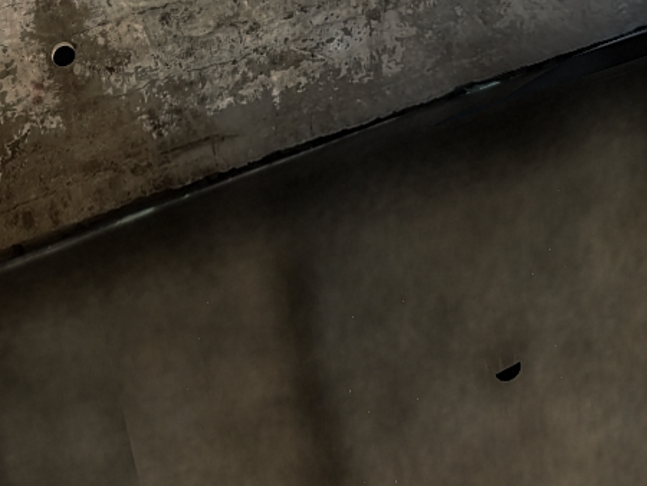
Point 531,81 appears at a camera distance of 3.32 meters.
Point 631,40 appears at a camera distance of 3.34 meters.
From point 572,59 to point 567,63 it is 0.01 meters.
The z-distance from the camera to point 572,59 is 3.32 meters.
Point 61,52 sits 3.03 meters from the camera.
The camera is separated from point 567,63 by 3.32 meters.
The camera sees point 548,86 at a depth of 3.33 meters.
